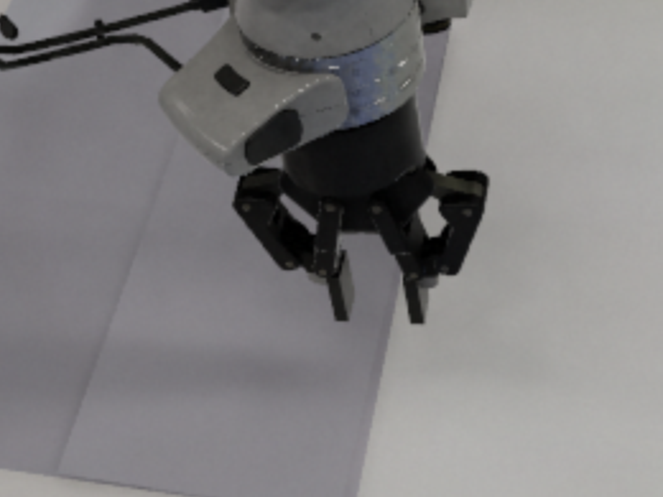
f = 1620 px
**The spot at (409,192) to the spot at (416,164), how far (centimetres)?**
About 2.0 centimetres

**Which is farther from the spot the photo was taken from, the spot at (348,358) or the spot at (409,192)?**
The spot at (348,358)

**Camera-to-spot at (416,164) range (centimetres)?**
About 83.2 centimetres

